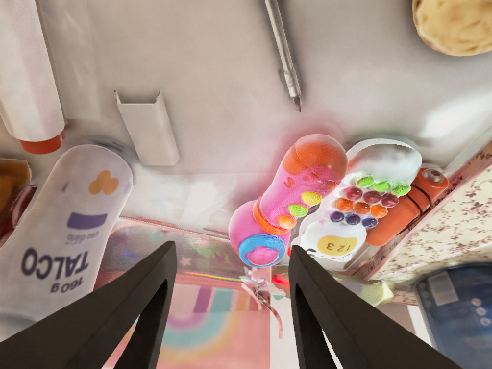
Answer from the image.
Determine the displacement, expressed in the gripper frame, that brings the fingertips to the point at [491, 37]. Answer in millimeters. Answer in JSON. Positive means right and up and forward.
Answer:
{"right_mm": 144, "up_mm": 77, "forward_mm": 93}
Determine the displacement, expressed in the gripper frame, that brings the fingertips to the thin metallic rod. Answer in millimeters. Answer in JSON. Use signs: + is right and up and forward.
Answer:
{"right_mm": 40, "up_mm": 42, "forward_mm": 115}
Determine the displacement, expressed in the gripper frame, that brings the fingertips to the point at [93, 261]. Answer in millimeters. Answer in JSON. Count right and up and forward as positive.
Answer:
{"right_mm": -102, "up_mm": -63, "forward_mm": 62}
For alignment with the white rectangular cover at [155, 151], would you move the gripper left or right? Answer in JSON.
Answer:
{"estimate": "left"}
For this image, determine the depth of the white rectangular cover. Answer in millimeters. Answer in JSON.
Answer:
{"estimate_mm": 246}
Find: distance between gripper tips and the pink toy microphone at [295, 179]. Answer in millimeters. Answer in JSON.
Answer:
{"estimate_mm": 113}
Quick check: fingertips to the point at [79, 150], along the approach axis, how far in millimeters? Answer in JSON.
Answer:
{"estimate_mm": 136}
